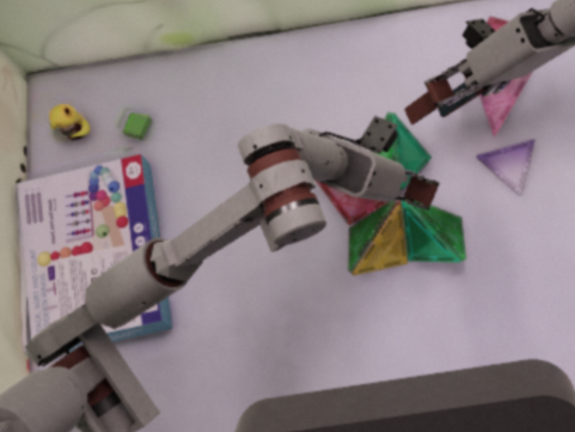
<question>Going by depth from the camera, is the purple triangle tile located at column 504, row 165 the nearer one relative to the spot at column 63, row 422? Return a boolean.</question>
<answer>False</answer>
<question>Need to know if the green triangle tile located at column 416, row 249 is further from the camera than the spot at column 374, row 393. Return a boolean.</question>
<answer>True</answer>
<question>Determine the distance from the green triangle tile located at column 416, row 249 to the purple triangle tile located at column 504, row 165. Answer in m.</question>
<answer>About 0.15m apart.</answer>
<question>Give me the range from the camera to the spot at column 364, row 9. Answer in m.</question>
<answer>The depth is 1.36m.</answer>
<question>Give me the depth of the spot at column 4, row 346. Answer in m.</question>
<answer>Maybe 1.25m.</answer>
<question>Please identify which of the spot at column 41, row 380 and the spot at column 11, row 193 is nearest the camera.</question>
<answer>The spot at column 41, row 380 sits closer.</answer>
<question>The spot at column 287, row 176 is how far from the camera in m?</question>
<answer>About 0.86m.</answer>
